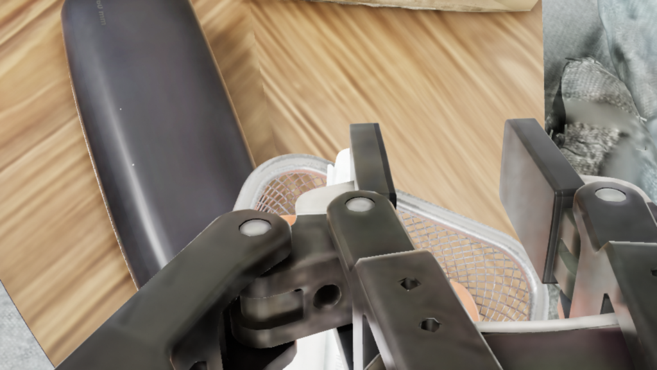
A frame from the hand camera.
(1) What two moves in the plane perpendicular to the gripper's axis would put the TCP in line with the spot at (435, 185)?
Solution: right 0.033 meters and down 0.093 meters
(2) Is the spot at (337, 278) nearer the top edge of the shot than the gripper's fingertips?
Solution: no
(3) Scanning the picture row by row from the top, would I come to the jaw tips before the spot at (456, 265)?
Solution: yes
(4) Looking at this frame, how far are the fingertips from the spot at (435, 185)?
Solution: about 0.191 meters
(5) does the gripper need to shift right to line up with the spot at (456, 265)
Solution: yes
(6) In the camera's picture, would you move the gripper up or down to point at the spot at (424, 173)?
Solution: down
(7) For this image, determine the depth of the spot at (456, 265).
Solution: about 0.237 meters
